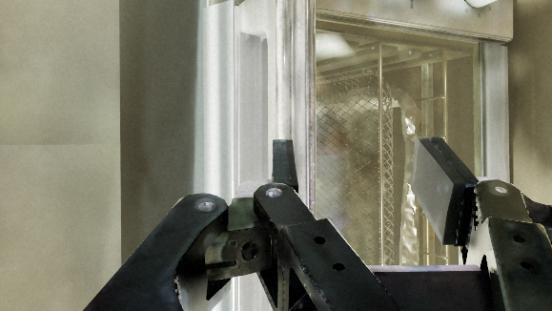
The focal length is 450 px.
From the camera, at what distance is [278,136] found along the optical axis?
0.216m

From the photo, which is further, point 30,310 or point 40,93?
point 40,93

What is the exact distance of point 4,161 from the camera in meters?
0.698

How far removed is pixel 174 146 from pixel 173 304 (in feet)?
0.852

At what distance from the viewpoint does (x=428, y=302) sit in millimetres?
90

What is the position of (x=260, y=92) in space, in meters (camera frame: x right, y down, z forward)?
(-0.009, -0.037, 0.266)

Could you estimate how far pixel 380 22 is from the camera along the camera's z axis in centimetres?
30.9

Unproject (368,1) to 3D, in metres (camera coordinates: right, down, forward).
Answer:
(0.061, -0.102, 0.301)

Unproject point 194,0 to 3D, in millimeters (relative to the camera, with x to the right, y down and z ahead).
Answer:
(-55, -105, 302)

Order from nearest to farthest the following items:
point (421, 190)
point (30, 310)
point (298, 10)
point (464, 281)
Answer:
point (464, 281) < point (421, 190) < point (298, 10) < point (30, 310)

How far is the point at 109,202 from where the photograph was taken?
734mm

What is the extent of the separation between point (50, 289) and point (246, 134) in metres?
0.495

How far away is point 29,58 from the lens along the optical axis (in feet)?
1.991

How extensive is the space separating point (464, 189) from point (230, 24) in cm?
17.7

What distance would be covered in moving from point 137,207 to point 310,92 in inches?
10.03

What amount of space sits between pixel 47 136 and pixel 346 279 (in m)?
0.762

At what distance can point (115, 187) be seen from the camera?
2.486 ft

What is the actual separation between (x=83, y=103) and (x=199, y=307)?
673 mm

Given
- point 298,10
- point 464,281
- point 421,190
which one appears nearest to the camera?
point 464,281

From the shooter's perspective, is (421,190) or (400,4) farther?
(400,4)

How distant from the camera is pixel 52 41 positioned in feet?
1.967

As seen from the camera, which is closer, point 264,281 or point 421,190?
point 264,281

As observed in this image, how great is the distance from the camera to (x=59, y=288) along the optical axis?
0.619m
